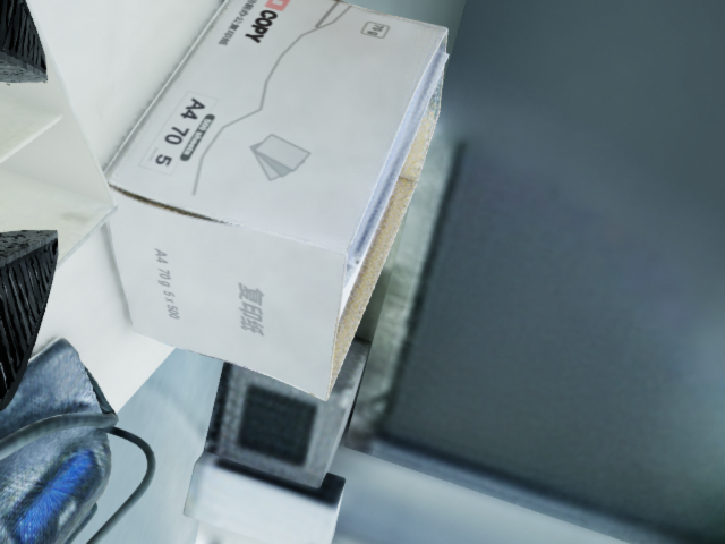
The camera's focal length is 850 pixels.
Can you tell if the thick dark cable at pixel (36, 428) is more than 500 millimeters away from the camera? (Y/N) Y
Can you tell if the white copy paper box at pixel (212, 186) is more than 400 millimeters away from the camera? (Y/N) Y
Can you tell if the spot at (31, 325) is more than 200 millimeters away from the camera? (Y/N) N
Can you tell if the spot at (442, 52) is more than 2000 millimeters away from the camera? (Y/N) N
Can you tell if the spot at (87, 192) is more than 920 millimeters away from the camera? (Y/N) N
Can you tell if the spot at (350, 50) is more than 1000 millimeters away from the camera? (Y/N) N
